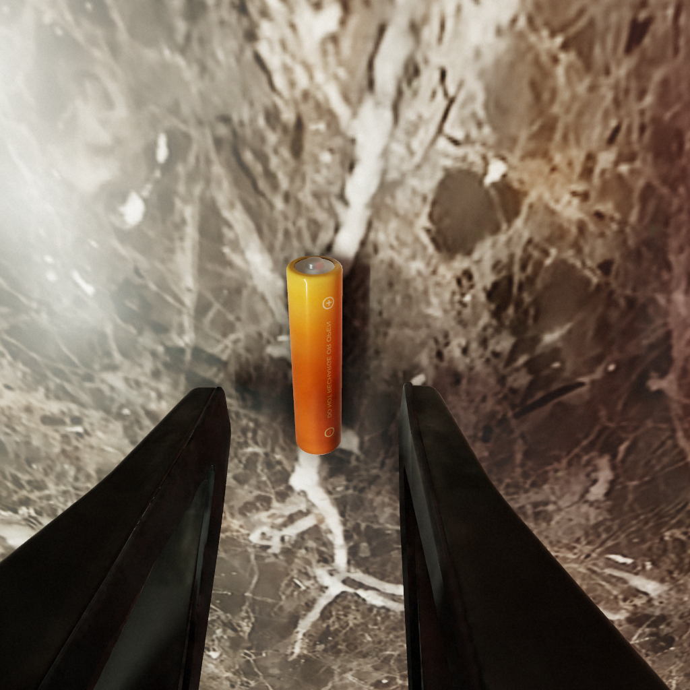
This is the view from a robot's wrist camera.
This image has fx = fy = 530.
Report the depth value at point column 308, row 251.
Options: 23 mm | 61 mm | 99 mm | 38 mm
99 mm
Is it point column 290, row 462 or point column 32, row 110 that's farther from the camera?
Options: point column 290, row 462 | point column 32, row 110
point column 290, row 462
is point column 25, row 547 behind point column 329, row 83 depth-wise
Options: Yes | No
No
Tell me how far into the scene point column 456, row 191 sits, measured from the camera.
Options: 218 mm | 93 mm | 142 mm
93 mm
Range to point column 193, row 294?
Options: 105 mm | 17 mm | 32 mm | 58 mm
105 mm
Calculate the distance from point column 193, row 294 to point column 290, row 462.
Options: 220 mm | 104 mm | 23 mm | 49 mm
49 mm
